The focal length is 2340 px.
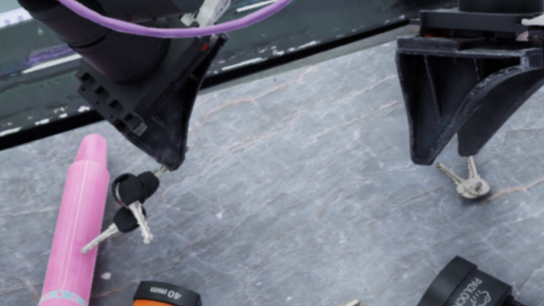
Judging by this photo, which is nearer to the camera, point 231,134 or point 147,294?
point 147,294

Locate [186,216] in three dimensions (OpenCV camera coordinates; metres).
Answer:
(-0.064, 0.048, 1.749)

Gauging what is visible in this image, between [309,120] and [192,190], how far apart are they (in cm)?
11.1

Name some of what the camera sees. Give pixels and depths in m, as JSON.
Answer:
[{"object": "small silver keys", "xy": [467, 187], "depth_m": 1.741}, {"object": "pink microphone", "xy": [69, 282], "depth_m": 1.664}]

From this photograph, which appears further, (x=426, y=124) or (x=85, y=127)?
(x=85, y=127)

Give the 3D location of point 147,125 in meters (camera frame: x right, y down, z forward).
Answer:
(-0.088, -0.019, 1.655)

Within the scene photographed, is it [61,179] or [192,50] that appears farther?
[61,179]

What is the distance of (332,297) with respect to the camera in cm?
168.7

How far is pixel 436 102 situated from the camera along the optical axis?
153.0 centimetres

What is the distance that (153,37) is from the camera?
1595 millimetres

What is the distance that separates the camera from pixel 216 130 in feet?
5.927

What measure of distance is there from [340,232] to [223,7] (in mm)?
218

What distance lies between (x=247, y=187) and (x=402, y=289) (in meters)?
0.154

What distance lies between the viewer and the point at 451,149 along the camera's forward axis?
1776 millimetres

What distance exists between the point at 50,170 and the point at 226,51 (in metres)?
0.179

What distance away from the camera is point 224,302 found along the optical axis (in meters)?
1.690

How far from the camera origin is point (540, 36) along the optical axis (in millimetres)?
1493

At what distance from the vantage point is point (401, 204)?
174.3 cm
